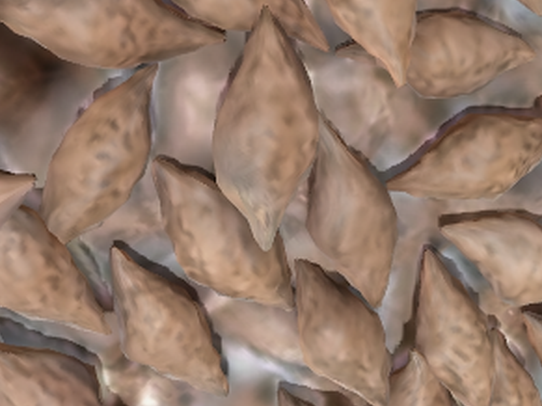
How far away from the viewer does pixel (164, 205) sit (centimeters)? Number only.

28.7

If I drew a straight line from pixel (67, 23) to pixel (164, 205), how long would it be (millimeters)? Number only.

58

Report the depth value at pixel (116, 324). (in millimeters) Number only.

309

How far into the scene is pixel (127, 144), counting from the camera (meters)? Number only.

0.264

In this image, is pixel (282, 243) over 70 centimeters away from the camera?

Nope

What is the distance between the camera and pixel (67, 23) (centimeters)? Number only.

25.4

